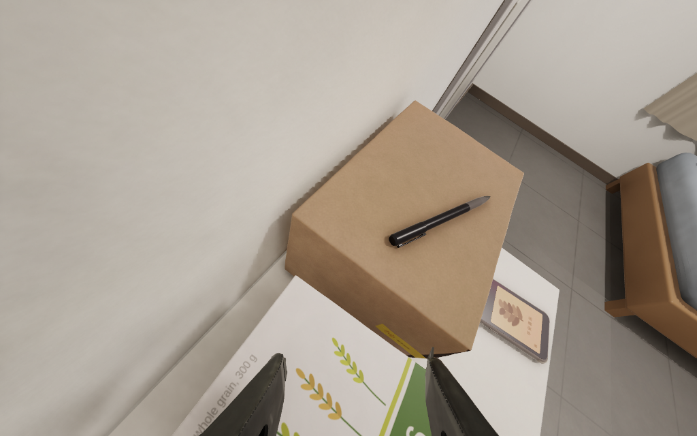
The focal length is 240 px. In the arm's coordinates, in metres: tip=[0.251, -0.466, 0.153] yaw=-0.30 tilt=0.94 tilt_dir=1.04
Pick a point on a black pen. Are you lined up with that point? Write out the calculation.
Black pen: pixel (433, 221)
Going straight down, the gripper lands at: (317, 360)
Gap right in the picture ≈ 0.094 m
Gap up in the picture ≈ 0.118 m
Picture right, in the arm's axes = (cos(yaw), sin(yaw)) = (cos(-0.30), sin(-0.30)) = (0.955, -0.296)
Picture up, in the arm's axes = (-sin(yaw), cos(yaw)) = (0.296, 0.955)
Move = gap right × picture right + gap up × picture up = 0.094 × (0.955, -0.296) + 0.118 × (0.296, 0.955) = (0.125, 0.085) m
New position = tip + move = (0.251, -0.466) + (0.125, 0.085) = (0.376, -0.381) m
Distance to move = √(0.125² + 0.085²) = 0.151 m
Lined up (within 0.02 m)? 0.151 ≥ 0.02, so no
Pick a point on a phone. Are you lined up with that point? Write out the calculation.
Phone: pixel (523, 328)
Going straight down, the gripper lands at: (317, 360)
Gap right in the picture ≈ 0.322 m
Gap up in the picture ≈ 0.052 m
Picture right, in the arm's axes = (cos(yaw), sin(yaw)) = (cos(-0.30), sin(-0.30)) = (0.955, -0.296)
Picture up, in the arm's axes = (-sin(yaw), cos(yaw)) = (0.296, 0.955)
Move = gap right × picture right + gap up × picture up = 0.322 × (0.955, -0.296) + 0.052 × (0.296, 0.955) = (0.323, -0.046) m
New position = tip + move = (0.251, -0.466) + (0.323, -0.046) = (0.574, -0.512) m
Distance to move = √(0.323² + (-0.046)²) = 0.326 m
Lined up (within 0.02 m)? 0.326 ≥ 0.02, so no
